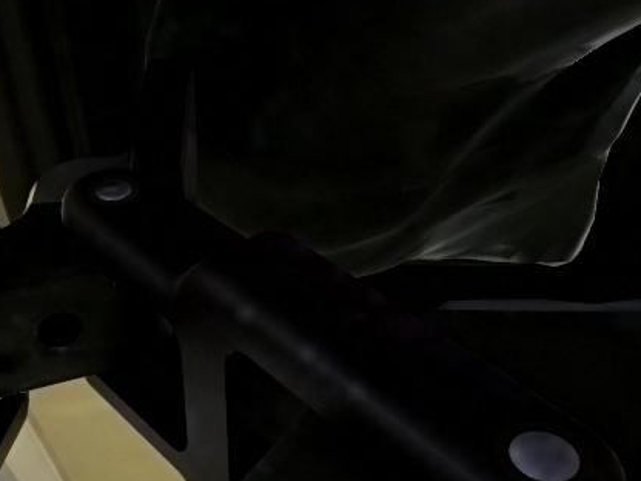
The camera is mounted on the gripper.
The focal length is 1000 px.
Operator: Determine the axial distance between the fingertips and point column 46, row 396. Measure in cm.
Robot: Approx. 10.4 cm.
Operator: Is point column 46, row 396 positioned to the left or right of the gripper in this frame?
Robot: For point column 46, row 396, it's left.
